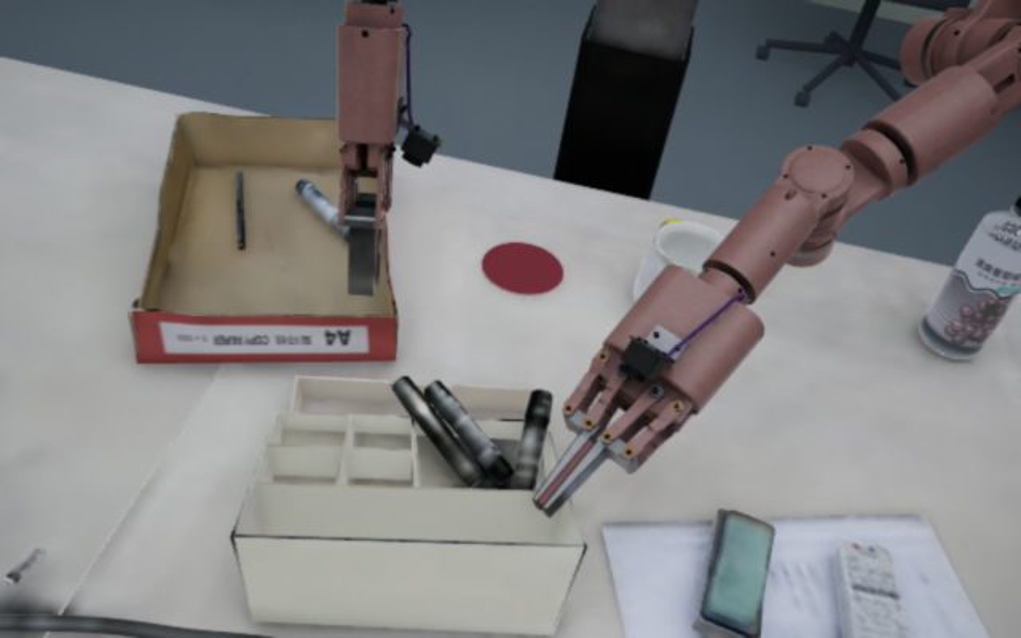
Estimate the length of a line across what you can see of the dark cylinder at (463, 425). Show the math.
True span ~ 9.6 cm
Edge pixels: (429, 384), (507, 479)
Span in the image = sqrt((507 - 429)**2 + (479 - 384)**2) = 123 px
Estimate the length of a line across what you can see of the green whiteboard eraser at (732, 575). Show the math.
True span ~ 4.8 cm
Edge pixels: (703, 570), (767, 581)
Span in the image = sqrt((767 - 703)**2 + (581 - 570)**2) = 65 px
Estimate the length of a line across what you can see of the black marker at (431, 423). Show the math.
True span ~ 10.2 cm
Edge pixels: (397, 379), (476, 483)
Span in the image = sqrt((476 - 397)**2 + (483 - 379)**2) = 131 px
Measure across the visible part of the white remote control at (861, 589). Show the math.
True span ~ 4.9 cm
Edge pixels: (837, 593), (899, 585)
Span in the image = sqrt((899 - 837)**2 + (593 - 585)**2) = 63 px
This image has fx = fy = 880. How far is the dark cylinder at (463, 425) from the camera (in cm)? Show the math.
Depth = focal length * true span / span in the image = 880 * 9.6 / 123 = 68.7 cm
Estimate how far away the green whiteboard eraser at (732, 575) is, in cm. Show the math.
Depth = focal length * true span / span in the image = 880 * 4.8 / 65 = 65.0 cm
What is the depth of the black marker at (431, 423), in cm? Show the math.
Depth = focal length * true span / span in the image = 880 * 10.2 / 131 = 68.5 cm
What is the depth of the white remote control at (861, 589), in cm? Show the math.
Depth = focal length * true span / span in the image = 880 * 4.9 / 63 = 68.4 cm
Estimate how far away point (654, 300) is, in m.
0.651
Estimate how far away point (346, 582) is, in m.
0.590
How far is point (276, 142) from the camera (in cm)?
102.6
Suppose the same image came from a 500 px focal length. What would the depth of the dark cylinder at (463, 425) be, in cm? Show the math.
Depth = focal length * true span / span in the image = 500 * 9.6 / 123 = 39.0 cm
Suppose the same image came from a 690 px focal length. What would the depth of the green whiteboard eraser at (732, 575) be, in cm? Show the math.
Depth = focal length * true span / span in the image = 690 * 4.8 / 65 = 51.0 cm
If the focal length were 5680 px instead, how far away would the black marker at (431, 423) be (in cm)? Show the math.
Depth = focal length * true span / span in the image = 5680 * 10.2 / 131 = 442.3 cm
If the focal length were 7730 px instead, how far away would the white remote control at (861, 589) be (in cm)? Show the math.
Depth = focal length * true span / span in the image = 7730 * 4.9 / 63 = 601.2 cm
